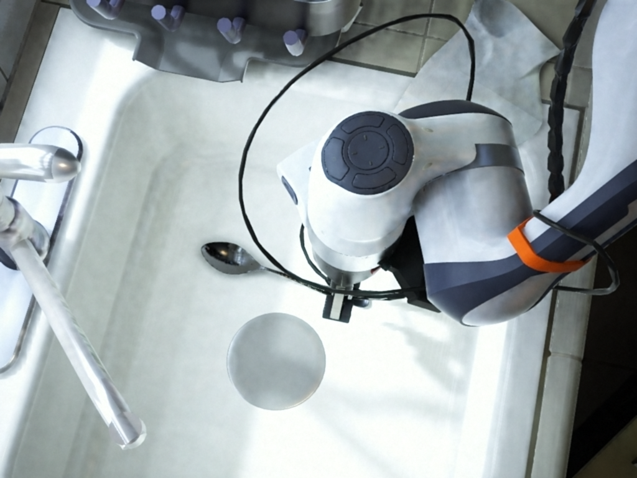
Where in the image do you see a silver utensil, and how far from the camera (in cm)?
(234, 260), 117.1 cm

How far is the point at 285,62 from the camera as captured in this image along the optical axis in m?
1.01

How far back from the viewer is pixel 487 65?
1.04m

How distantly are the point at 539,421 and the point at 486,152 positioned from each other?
0.895 ft

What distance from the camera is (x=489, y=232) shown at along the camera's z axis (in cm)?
78.4

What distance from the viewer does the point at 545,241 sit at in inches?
28.86

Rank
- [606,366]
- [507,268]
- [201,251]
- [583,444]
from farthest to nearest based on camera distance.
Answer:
[606,366] > [583,444] > [201,251] > [507,268]

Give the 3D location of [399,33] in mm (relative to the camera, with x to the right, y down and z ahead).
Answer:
(84, -213, 1052)

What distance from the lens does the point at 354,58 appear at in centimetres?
104.3

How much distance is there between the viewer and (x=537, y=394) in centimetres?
93.4

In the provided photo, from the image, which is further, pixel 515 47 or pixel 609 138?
pixel 515 47

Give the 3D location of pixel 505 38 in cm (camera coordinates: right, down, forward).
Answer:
(19.3, -20.8, 104.8)

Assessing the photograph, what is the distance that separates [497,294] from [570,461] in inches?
39.03

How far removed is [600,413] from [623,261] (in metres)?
0.36

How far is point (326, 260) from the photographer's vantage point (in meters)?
0.92

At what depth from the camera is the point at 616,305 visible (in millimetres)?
1911

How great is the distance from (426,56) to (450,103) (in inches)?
8.63

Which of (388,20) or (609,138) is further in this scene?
(388,20)
